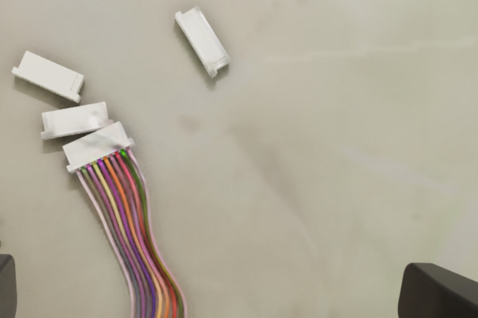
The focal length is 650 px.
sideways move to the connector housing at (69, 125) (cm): left: 3.8
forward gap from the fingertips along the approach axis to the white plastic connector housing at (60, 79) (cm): 11.6
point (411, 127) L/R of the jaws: right
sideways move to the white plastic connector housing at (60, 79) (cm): left: 4.1
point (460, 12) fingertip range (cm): 16.3
